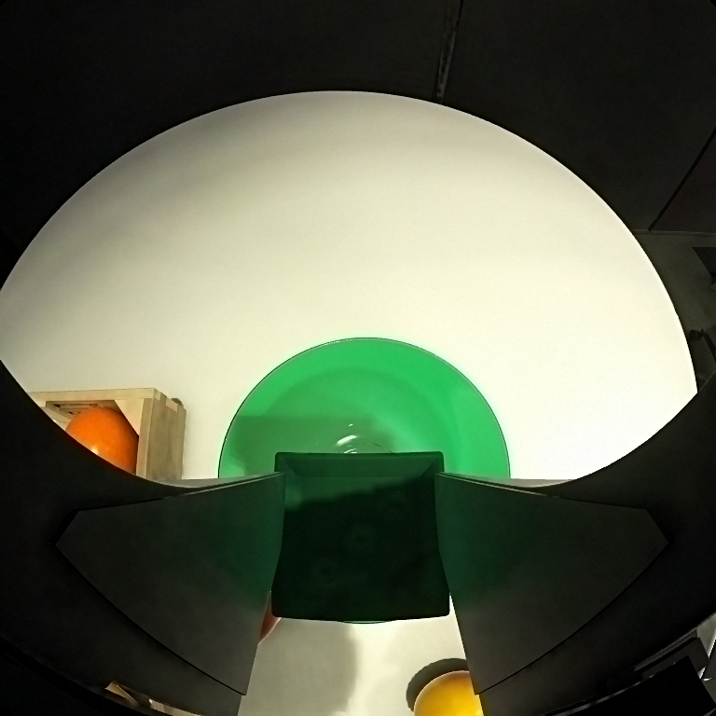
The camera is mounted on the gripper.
Q1. Which one is more in the foreground, the block @ 384,562 or pixel 150,214?
A1. The block @ 384,562 is nearer the lens.

Q2. Work out how far pixel 272,289 is from the block @ 384,562. Roughly is fine.
A2. Just about 27cm.

Q3. Give the 3D distance separating pixel 194,425 and pixel 448,276. Roughly is fine.
A3. Around 27cm, point to point.

Q4. Distance, pixel 451,511 to pixel 535,225? Roughly is fine.
A4. Somewhere around 39cm.

Q5. Range to pixel 448,276? Roughly is fine.
A5. It's about 32cm away.

